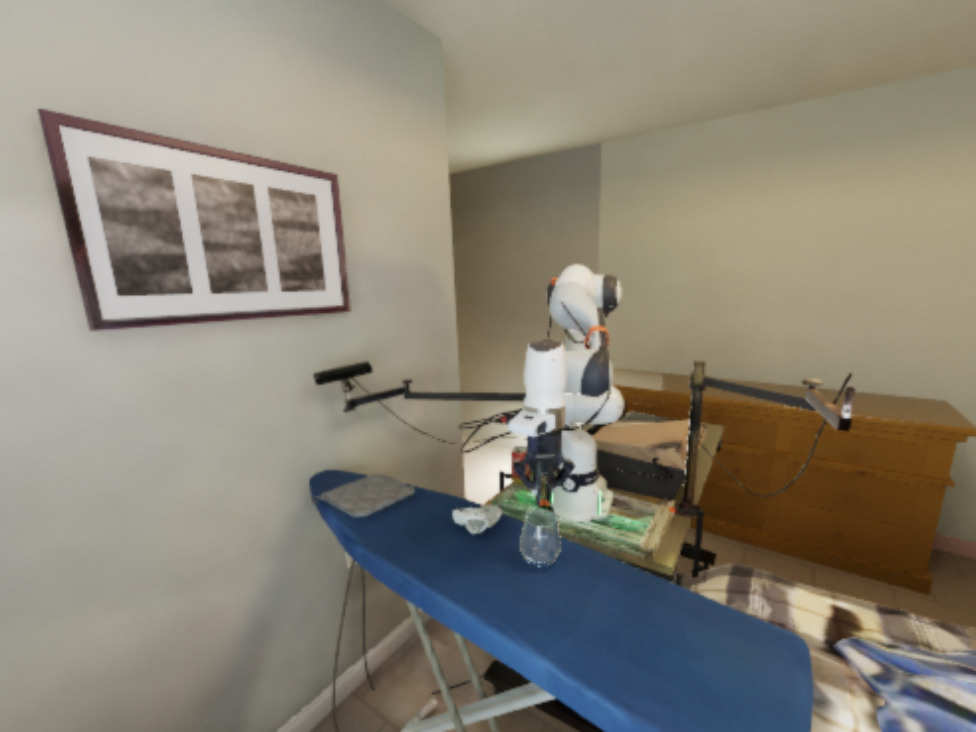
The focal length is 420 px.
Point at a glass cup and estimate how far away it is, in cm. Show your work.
Position in the image: (538, 538)
Edges: (540, 510), (540, 566)
Size in the image = 566 − 510 = 56 px
Real size ≈ 12.1 cm
Depth = focal length × real size ÷ size in the image = 420 × 12.1 ÷ 56 = 90.8 cm
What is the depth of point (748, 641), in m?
0.745
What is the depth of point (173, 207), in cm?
100.5
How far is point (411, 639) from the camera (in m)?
1.851
